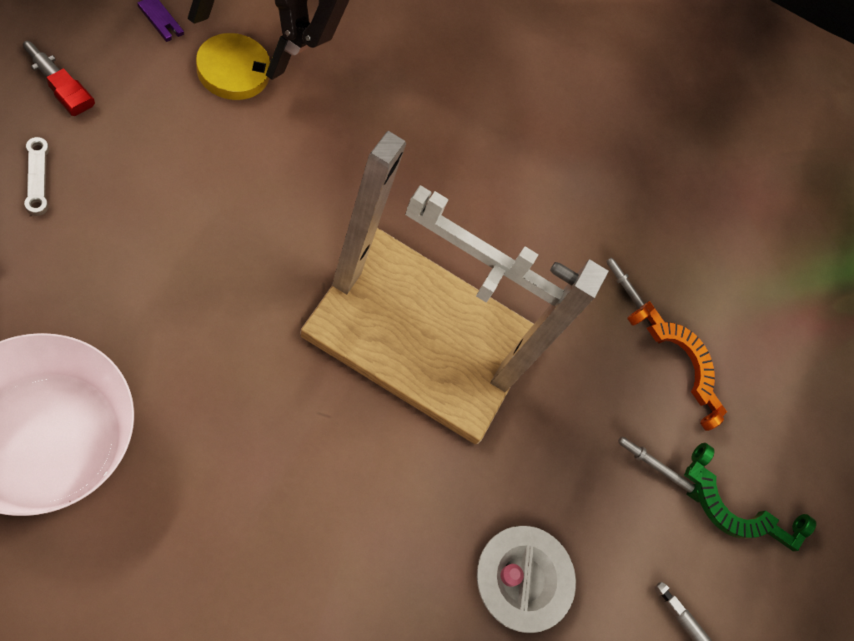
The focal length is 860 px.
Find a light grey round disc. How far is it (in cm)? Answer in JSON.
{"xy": [540, 557], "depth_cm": 63.0}
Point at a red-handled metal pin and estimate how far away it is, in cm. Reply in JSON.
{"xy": [59, 83], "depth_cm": 69.1}
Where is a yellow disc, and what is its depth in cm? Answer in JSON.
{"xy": [247, 67], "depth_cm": 73.8}
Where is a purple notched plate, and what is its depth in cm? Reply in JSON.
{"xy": [160, 14], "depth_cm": 74.8}
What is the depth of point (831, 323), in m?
0.784
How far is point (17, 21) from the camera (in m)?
0.720
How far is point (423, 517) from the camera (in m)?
0.630
